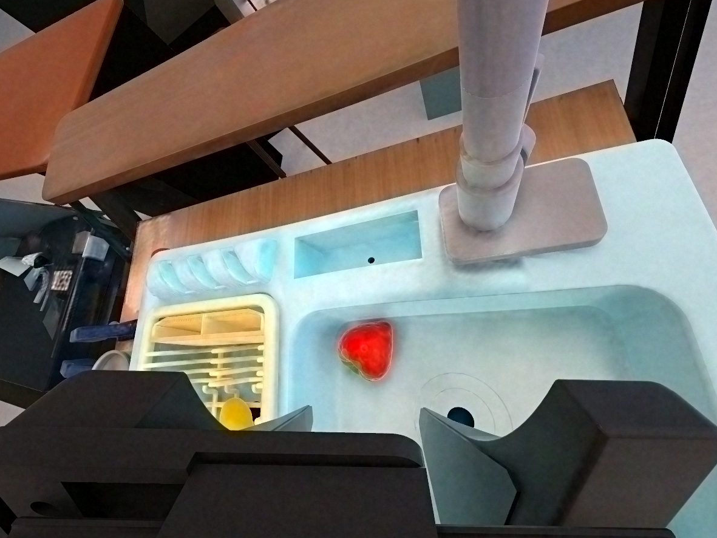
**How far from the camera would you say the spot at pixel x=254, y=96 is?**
9.9 inches

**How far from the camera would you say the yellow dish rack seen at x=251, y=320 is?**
8.9 inches

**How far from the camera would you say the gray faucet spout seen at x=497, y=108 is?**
3.1 inches

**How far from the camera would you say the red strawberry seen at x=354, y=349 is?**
7.6 inches

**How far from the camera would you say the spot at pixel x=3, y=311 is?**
24.5 inches

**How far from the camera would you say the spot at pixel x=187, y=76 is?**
11.8 inches

